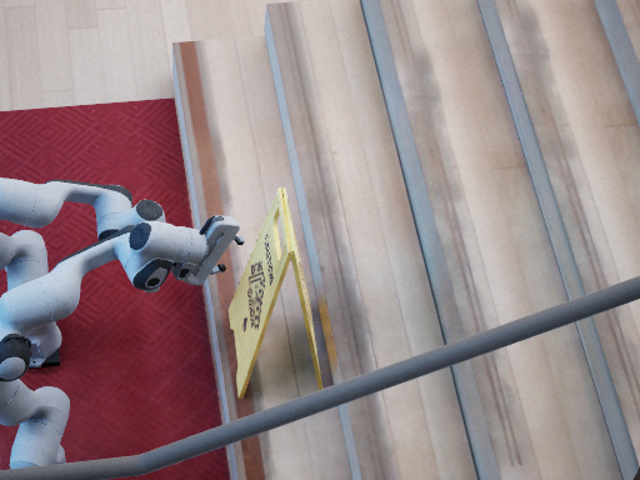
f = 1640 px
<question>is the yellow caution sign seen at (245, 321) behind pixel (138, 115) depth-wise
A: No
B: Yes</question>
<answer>A</answer>
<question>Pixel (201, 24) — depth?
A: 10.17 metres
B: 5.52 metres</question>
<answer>B</answer>
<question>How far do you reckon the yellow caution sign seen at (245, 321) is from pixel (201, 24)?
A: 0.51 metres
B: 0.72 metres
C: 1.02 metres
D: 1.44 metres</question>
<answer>D</answer>
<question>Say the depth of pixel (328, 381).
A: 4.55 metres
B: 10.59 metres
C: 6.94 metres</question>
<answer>A</answer>
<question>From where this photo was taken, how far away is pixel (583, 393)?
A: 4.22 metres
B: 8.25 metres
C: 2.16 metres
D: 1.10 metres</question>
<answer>A</answer>
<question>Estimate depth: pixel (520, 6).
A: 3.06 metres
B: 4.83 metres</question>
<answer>B</answer>
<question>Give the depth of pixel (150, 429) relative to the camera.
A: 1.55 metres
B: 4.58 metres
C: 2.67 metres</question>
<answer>B</answer>
